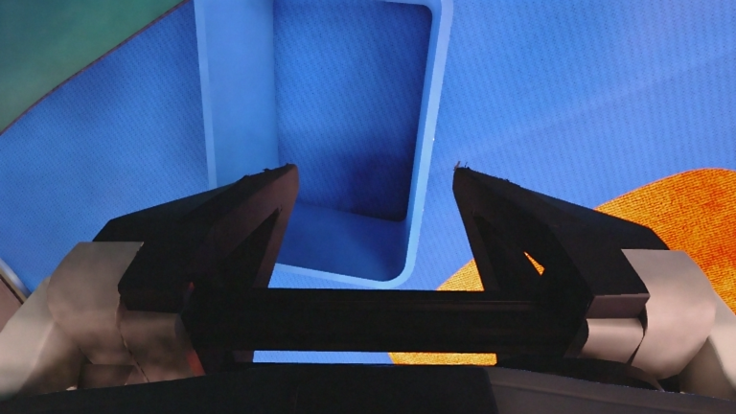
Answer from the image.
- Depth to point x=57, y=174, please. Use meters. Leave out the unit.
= 0.338
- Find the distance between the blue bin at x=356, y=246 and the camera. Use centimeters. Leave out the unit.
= 27.3
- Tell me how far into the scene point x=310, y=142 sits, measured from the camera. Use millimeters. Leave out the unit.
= 296
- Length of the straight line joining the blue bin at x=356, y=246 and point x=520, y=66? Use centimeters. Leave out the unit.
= 15.5
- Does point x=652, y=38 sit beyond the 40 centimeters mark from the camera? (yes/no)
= no
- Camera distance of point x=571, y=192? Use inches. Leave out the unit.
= 10.8
